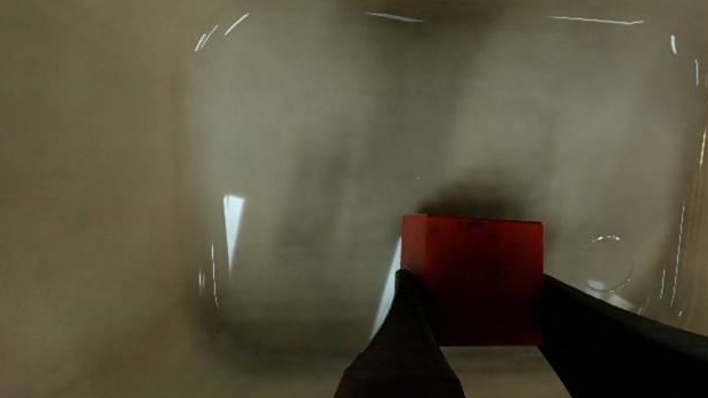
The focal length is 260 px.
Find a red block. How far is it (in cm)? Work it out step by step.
Position in the image: (505, 277)
Endpoints: (472, 216), (472, 346)
Span in the image = 346 - 216 = 130 px
Real span ~ 4.9 cm
Distance from the camera = focal length * real span / span in the image = 260 * 4.9 / 130 = 9.8 cm
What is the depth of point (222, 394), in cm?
13.8
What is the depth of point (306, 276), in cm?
16.2
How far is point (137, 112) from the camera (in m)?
0.119
